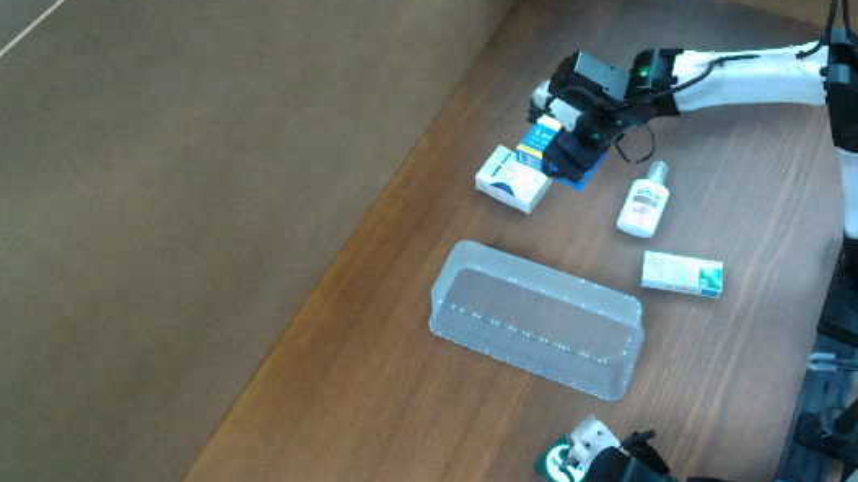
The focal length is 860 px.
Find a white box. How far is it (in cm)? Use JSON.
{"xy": [525, 186], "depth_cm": 142.2}
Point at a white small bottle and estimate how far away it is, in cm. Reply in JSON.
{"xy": [635, 209], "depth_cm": 139.6}
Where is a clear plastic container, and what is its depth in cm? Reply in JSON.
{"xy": [520, 313], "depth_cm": 121.7}
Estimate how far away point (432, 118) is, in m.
1.56
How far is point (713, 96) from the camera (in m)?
1.05
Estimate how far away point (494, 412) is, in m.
1.23
